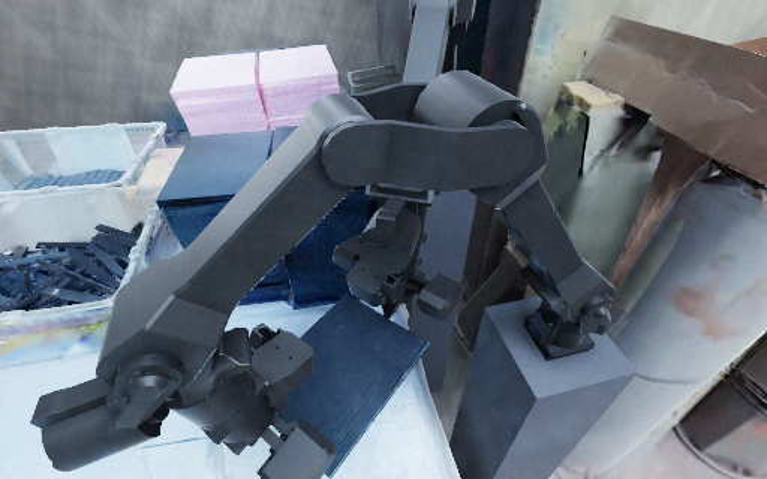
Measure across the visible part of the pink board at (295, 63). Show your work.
Real span ≈ 15.7 cm
Edges: (259, 69), (330, 59)
Span in the image = √((330 - 259)² + (69 - 59)²) = 72 px
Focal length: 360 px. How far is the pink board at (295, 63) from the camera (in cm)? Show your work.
Distance from the camera = focal length · real span / span in the image = 360 · 15.7 / 72 = 78.5 cm
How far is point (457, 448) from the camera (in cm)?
80.0
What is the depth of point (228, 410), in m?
0.293
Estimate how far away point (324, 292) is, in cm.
75.2
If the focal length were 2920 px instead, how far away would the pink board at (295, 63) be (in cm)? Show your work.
Distance from the camera = focal length · real span / span in the image = 2920 · 15.7 / 72 = 636.7 cm
